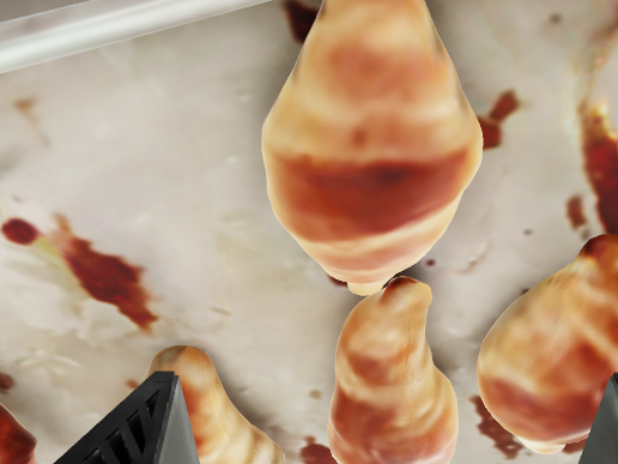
As far as I can tell, the point at (x=442, y=184) is 13.6 cm from the camera.
Measured from the camera, the farther of the croissant at (x=364, y=127) and the point at (x=65, y=198) is the point at (x=65, y=198).
The camera depth at the point at (x=220, y=342) is 21.2 cm.
From the camera, the point at (x=224, y=431) is more distant than the point at (x=565, y=25) by 7.1 cm.
The point at (x=280, y=303) and the croissant at (x=364, y=127) are 8.4 cm apart.
From where the picture was taken, the point at (x=65, y=309) is about 20.5 cm away.
